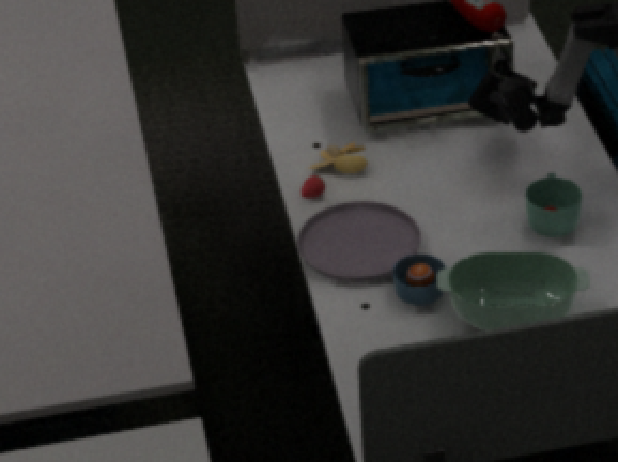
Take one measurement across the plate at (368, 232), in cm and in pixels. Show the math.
Physical span ≈ 27.2 cm
Opposite edges: (297, 241), (420, 241)
Span in the image = 420 − 297 = 123 px
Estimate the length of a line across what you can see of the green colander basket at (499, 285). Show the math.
Physical span ≈ 27.6 cm
Opposite edges: (449, 290), (577, 290)
Span in the image = 577 − 449 = 128 px
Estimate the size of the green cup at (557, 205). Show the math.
Physical span ≈ 12.0 cm
Opposite edges: (526, 205), (581, 205)
Span in the image = 581 − 526 = 55 px
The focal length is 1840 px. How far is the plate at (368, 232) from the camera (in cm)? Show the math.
Distance = focal length × physical span / span in the image = 1840 × 27.2 / 123 = 406.9 cm
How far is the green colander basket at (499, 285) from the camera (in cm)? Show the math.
Distance = focal length × physical span / span in the image = 1840 × 27.6 / 128 = 396.8 cm
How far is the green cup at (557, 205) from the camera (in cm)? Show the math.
Distance = focal length × physical span / span in the image = 1840 × 12.0 / 55 = 401.5 cm
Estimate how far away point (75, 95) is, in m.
4.285
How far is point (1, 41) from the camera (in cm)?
448.8
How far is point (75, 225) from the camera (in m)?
3.877
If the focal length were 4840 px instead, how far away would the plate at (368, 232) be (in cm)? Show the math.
Distance = focal length × physical span / span in the image = 4840 × 27.2 / 123 = 1070.3 cm
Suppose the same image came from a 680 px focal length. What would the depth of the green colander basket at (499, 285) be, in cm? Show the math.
Distance = focal length × physical span / span in the image = 680 × 27.6 / 128 = 146.6 cm
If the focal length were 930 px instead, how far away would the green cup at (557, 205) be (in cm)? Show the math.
Distance = focal length × physical span / span in the image = 930 × 12.0 / 55 = 202.9 cm
